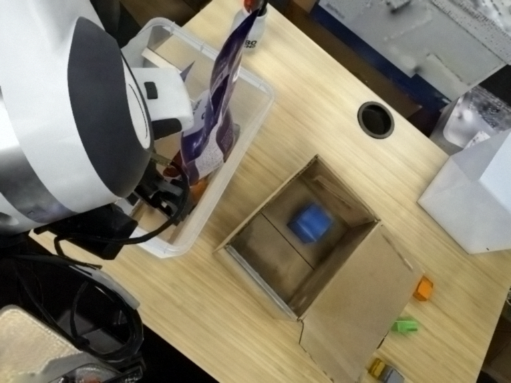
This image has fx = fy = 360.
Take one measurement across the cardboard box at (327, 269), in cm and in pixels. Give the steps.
True span ≈ 29.7 cm
Edge pixels: (263, 201), (387, 333)
Span in the image = √((387 - 263)² + (333 - 201)²) = 181 px
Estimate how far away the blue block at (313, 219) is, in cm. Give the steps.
True span ≈ 6.7 cm
Edge pixels: (297, 236), (322, 211)
Span in the image = √((322 - 297)² + (236 - 211)²) = 35 px
Distance = focal length · true span / span in the image = 360 · 6.7 / 35 = 68.9 cm
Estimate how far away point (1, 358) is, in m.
0.57
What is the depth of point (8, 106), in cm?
16.7
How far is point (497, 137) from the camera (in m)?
0.72
